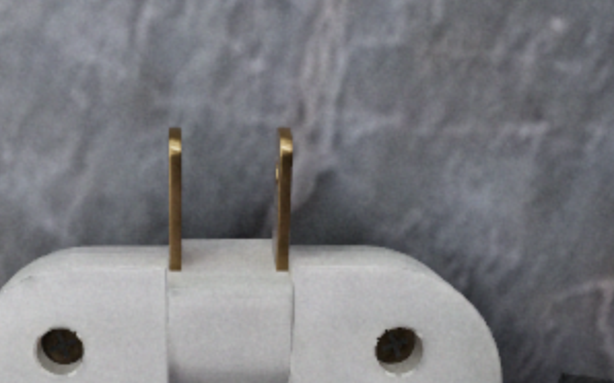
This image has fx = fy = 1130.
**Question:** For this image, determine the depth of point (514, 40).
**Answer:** 14.8 centimeters

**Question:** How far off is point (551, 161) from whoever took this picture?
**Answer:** 15.0 centimeters

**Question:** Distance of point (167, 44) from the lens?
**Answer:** 14.3 centimeters

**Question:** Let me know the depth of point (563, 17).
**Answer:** 14.8 centimeters

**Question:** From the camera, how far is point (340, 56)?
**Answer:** 14.6 centimeters

